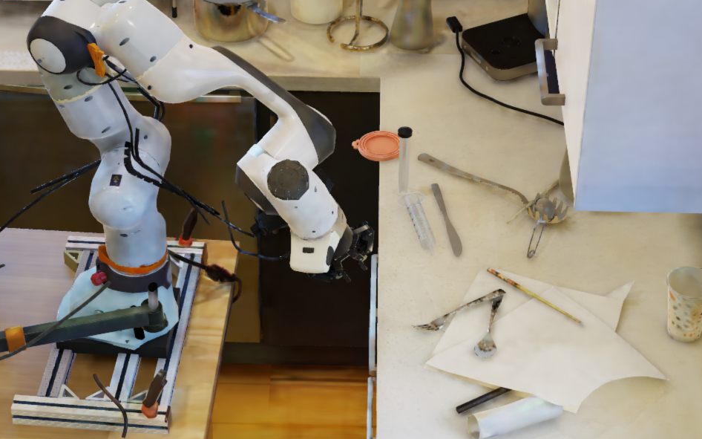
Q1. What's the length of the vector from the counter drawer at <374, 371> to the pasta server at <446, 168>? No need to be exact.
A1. about 0.5 metres

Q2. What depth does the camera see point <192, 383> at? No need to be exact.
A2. about 3.3 metres

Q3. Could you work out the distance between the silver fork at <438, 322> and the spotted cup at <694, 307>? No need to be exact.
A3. about 0.4 metres

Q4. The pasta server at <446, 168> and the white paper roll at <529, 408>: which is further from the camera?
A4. the pasta server

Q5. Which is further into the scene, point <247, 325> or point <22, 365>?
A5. point <247, 325>

